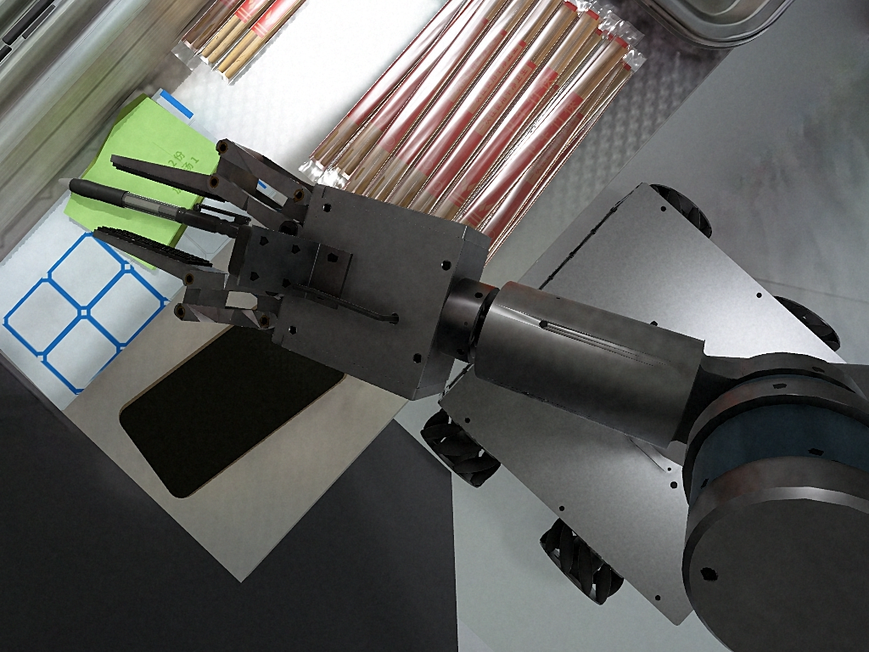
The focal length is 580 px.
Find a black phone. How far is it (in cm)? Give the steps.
Location: (266, 385)
Endpoints: (196, 350), (264, 440)
Span in pixels = sqrt((264 - 196)^2 + (440 - 350)^2) = 113 px
Real span ≈ 7.8 cm
Distance from the camera = focal length * real span / span in pixels = 580 * 7.8 / 113 = 40.0 cm
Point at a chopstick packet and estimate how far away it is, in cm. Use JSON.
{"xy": [423, 103], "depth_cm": 37.3}
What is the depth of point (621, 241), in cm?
104.9
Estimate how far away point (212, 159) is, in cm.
40.0
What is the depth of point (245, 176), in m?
0.32
